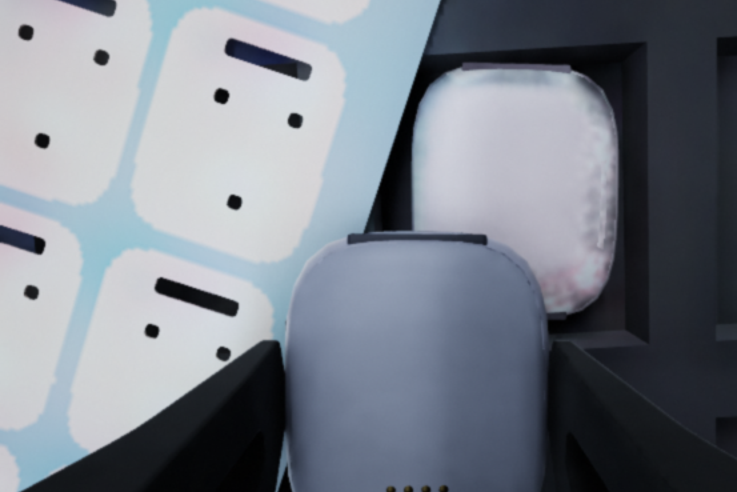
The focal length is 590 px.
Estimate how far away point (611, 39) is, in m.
0.12
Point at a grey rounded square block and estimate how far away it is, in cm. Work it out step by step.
Pixel: (413, 438)
Edge pixels: (287, 382), (543, 382)
Apparent size = 543 − 287 = 256 px
Actual size ≈ 4.1 cm
Distance from the camera = focal length × actual size / apparent size = 590 × 4.1 / 256 = 9.4 cm
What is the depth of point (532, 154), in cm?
12.1
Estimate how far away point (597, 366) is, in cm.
8.4
